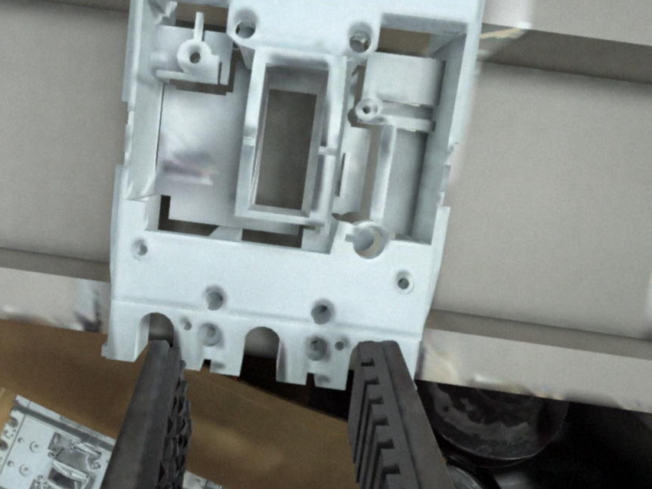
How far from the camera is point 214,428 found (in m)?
0.289

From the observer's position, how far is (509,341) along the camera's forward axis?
15.2cm

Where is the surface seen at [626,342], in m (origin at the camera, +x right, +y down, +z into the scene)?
(0.094, 0.031, 0.180)

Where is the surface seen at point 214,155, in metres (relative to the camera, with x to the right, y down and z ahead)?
(-0.030, -0.024, 0.141)

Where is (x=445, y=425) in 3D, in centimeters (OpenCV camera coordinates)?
(19.3, 29.8, 90.6)

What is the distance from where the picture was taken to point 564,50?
162 mm

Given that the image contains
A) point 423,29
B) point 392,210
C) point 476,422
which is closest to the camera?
point 423,29

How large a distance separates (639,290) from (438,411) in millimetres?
760

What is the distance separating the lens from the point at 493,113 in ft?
0.600

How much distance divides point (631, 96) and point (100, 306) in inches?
7.14

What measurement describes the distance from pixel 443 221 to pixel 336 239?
0.078 ft

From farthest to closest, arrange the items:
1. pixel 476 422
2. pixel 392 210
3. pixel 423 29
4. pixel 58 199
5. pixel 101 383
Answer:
pixel 476 422 → pixel 101 383 → pixel 58 199 → pixel 392 210 → pixel 423 29

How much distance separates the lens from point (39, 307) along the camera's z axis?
139 mm

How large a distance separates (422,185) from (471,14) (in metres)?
0.040

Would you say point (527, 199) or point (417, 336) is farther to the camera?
point (527, 199)

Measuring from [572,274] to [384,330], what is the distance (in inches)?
3.80

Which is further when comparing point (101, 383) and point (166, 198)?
point (101, 383)

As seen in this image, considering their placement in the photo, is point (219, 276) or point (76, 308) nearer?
point (219, 276)

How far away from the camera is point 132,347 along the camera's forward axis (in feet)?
0.394

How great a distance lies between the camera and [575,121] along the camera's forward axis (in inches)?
7.31

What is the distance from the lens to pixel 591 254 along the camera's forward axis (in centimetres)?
19.0

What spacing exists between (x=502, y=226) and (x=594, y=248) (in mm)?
32

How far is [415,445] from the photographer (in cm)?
8.0
